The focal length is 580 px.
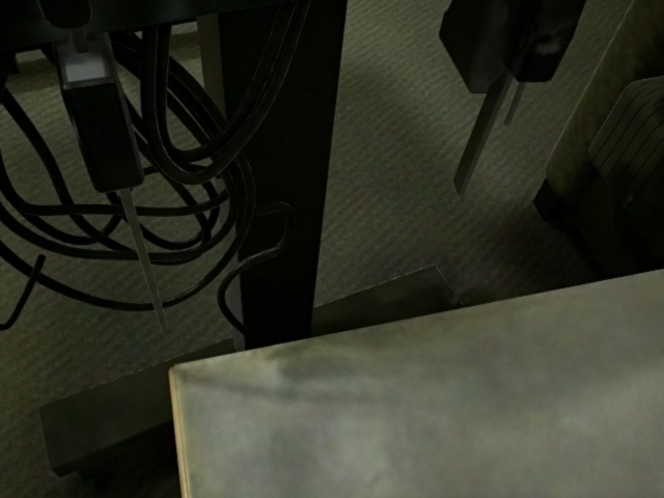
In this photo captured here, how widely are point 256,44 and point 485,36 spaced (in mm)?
146

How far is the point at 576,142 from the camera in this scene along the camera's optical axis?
983 mm

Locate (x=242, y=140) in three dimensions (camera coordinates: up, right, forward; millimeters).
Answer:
(52, -43, 279)

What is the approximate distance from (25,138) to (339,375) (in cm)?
100.8

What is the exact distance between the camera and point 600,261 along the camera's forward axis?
100.0 cm

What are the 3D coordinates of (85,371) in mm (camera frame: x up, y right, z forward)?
(-189, -378, 889)

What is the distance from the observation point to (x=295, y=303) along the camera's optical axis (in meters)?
0.679

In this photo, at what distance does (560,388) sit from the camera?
0.451m

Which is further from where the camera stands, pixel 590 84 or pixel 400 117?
pixel 400 117

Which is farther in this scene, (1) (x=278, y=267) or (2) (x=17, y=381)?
(2) (x=17, y=381)

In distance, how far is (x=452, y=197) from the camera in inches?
46.03

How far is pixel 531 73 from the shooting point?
1.052 ft

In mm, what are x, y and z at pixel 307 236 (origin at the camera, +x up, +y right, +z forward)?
(13, -24, 581)

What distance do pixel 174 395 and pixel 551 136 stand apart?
3.717 ft

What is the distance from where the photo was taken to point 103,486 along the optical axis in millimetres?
795

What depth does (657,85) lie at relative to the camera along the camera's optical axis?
77.7 centimetres

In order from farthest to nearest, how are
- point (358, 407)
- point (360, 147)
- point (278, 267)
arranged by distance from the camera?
point (360, 147)
point (278, 267)
point (358, 407)

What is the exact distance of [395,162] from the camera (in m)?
1.215

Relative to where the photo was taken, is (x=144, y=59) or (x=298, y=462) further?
(x=298, y=462)

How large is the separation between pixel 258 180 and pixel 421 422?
233 mm

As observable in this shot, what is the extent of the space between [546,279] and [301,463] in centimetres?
79.1

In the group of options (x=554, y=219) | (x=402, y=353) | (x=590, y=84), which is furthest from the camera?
(x=554, y=219)

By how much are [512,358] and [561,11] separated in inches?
10.59
